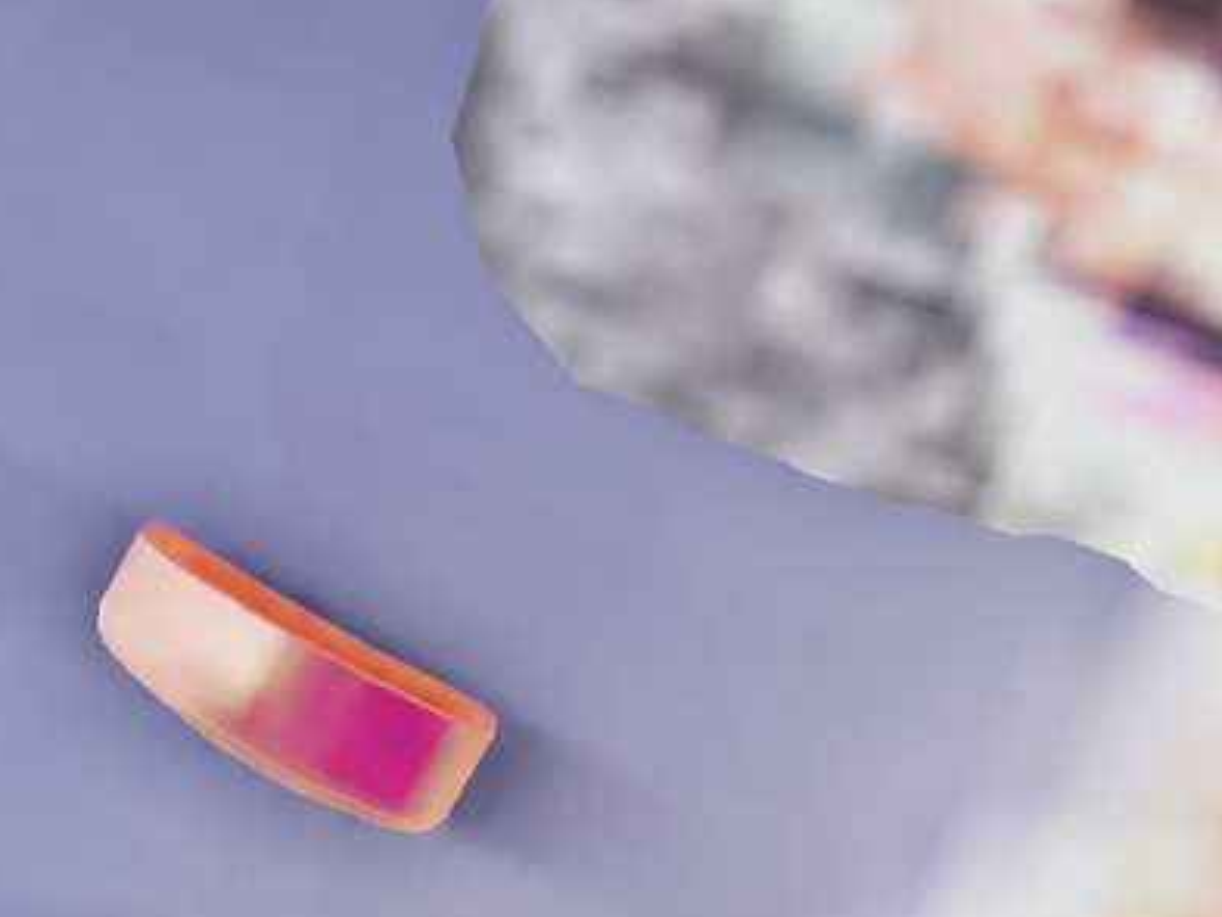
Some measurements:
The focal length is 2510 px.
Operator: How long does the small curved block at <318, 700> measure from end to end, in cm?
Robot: 3.3 centimetres.
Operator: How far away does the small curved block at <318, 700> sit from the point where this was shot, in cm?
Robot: 20.1 centimetres.
